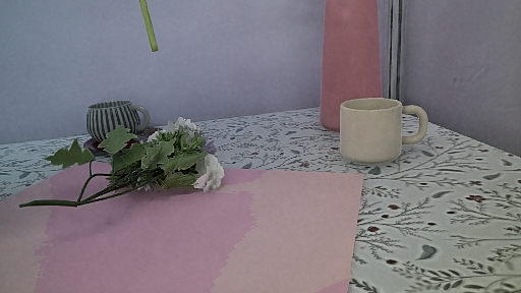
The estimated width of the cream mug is 131 millimeters.
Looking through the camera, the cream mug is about 546 millimeters away.
